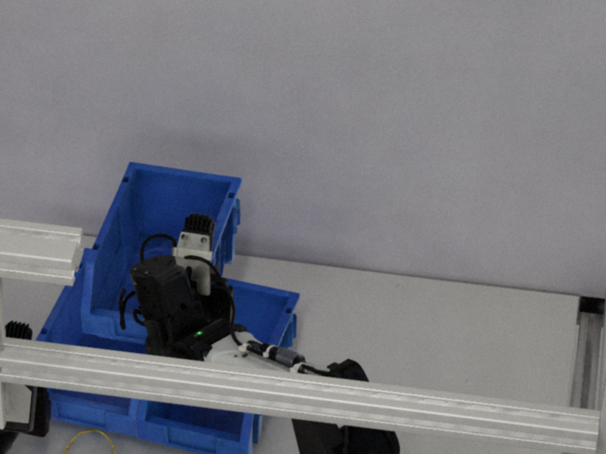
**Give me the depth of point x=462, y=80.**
10.9ft

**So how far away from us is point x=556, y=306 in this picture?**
11.6ft

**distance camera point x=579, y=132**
11.0ft

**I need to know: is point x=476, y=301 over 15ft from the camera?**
no

